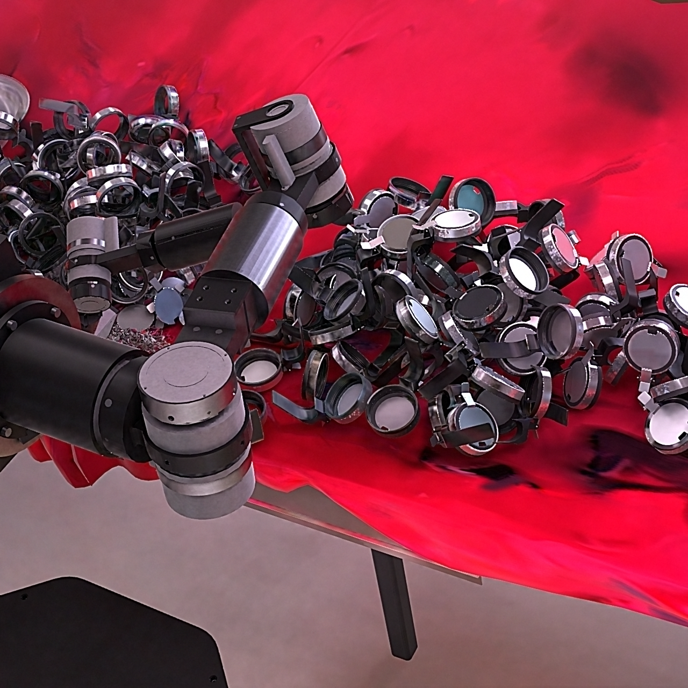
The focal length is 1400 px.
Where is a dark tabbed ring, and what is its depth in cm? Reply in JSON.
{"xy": [345, 393], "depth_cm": 195.3}
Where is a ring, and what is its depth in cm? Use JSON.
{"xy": [28, 145], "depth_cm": 245.5}
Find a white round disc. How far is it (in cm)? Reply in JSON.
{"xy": [261, 367], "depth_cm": 205.4}
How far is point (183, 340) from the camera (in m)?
1.43
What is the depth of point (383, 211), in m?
2.18
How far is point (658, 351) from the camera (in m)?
1.83
